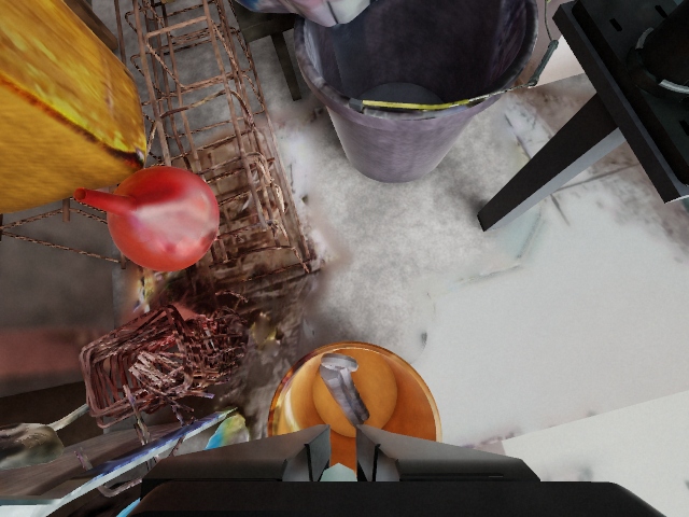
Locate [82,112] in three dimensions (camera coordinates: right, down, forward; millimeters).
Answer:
(-296, -165, 303)

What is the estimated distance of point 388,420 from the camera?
48.8 centimetres

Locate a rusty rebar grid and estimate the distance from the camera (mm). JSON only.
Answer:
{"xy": [157, 32], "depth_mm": 460}

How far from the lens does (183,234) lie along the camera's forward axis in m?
0.346

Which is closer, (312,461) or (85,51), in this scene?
(312,461)

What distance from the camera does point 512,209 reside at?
0.440m

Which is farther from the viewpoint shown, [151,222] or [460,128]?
[460,128]

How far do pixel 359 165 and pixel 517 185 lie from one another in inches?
11.60

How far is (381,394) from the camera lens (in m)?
0.499

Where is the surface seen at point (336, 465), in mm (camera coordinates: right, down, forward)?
(-2, 52, 67)

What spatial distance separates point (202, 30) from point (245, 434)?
834mm

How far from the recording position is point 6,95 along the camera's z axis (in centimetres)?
24.7

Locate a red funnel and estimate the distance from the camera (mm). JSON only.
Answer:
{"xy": [153, 198], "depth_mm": 327}

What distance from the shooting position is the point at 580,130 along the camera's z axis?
290 millimetres

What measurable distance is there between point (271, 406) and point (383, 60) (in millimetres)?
682

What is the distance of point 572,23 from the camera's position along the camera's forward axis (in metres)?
0.251

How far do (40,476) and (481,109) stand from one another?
0.708 m

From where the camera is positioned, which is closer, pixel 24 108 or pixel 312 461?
pixel 312 461

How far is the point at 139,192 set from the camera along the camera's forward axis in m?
0.325
